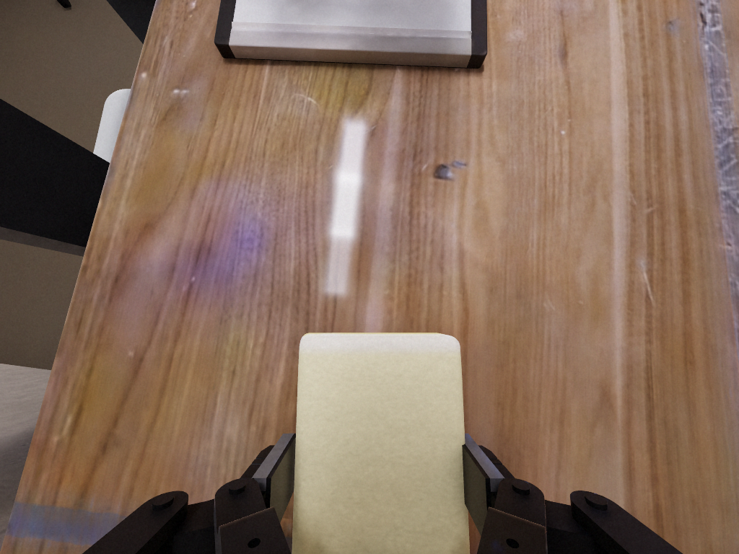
[request] which is deeper the point at (566, 5) or the point at (28, 375)
[reply] point at (28, 375)
[request] Tell me the distance from the viewpoint to the point at (529, 451). Report lengths in mm. Leave out the unit.
[reply] 174
[request] How long would a straight line from the point at (566, 5) to the point at (236, 440) be, in mm? Leave out the unit.
[reply] 430
[request] Which is the more distant of the point at (304, 129) and the point at (236, 440)?
[reply] point at (304, 129)
[request] The point at (330, 331) and the point at (47, 324): which one is nearer to the camera?
[reply] point at (330, 331)
[request] Checking: how far is the point at (28, 375) from the point at (330, 331), in mm? Leave out the unit.
[reply] 1453
